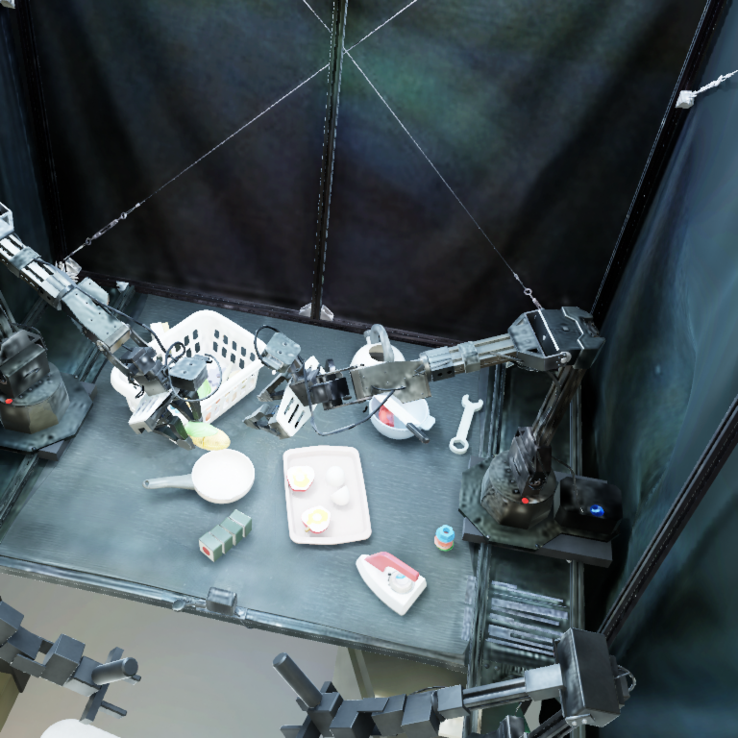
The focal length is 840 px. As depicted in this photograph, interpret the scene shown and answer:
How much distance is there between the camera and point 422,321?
1.905 metres

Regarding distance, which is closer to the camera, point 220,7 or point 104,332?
point 104,332

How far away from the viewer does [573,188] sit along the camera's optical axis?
1.615 metres

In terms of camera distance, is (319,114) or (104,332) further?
(319,114)

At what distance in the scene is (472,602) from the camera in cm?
147.1

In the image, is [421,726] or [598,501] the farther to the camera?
[598,501]

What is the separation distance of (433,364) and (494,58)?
584 millimetres

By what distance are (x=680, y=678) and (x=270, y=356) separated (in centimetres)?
73.1

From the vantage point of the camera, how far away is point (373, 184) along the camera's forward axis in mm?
1680

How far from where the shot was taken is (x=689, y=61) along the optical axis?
4.545 feet

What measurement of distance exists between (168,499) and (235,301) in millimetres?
552

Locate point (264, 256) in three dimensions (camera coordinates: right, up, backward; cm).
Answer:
(-22.8, 24.7, -184.8)

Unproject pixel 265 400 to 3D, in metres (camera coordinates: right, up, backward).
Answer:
(-0.173, -0.052, -1.416)

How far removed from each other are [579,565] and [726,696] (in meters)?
0.455

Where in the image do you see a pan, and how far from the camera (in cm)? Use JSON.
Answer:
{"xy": [213, 471], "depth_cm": 160.7}

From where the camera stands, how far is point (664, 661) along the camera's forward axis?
45.87 inches

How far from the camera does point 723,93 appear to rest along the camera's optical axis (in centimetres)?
124.8

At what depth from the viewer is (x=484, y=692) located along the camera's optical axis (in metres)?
1.021
